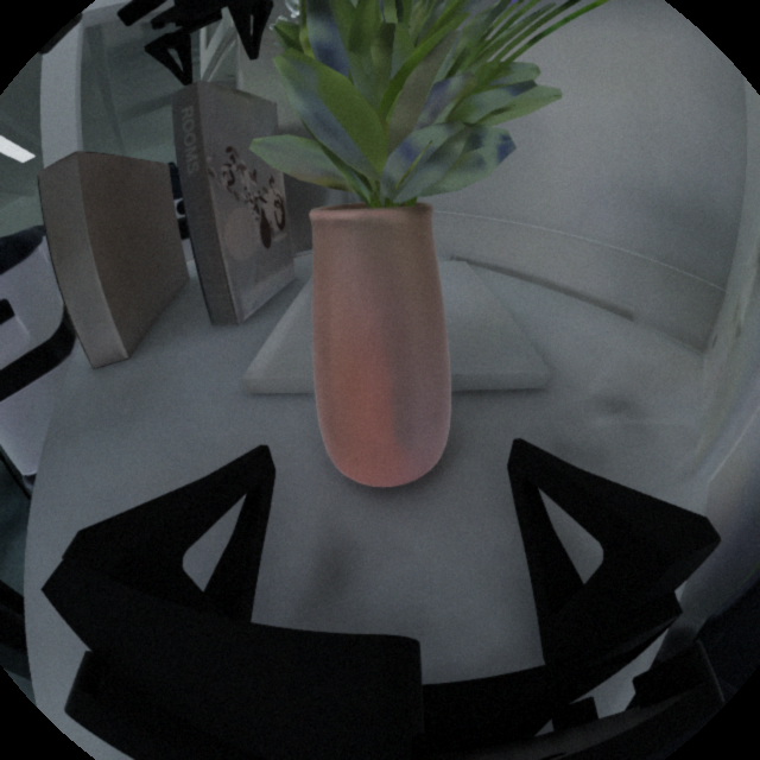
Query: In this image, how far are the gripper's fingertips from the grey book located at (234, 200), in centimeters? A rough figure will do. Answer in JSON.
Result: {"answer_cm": 32}
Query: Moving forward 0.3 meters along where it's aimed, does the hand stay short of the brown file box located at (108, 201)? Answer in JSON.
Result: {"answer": false}
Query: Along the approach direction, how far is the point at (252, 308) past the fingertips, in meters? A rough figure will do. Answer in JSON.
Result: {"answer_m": 0.26}
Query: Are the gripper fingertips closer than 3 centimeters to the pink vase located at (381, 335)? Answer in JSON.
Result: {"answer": false}
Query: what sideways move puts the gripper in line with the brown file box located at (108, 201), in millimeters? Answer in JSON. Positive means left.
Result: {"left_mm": 306}
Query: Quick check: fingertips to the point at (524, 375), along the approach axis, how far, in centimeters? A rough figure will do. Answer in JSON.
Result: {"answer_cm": 10}
